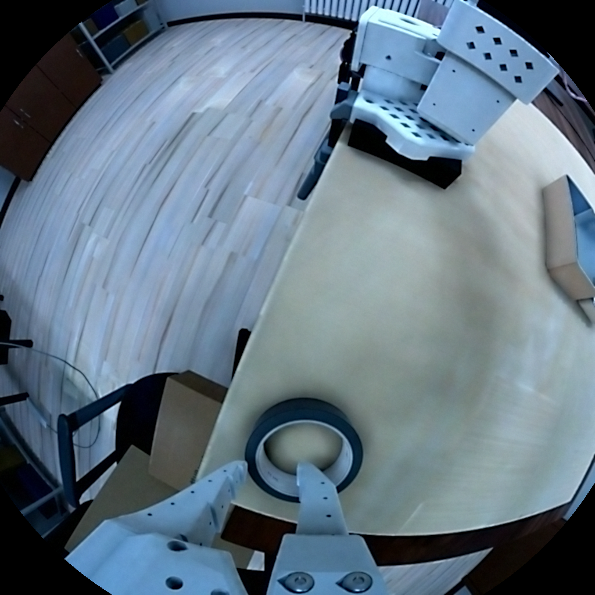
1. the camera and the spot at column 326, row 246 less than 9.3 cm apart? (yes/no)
no
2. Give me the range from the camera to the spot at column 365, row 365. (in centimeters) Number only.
12.9
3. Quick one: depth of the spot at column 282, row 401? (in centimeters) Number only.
12.7
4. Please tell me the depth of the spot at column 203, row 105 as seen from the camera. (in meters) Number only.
1.020
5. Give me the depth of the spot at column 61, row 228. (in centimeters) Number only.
94.9
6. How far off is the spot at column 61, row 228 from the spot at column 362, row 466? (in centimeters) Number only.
180.7
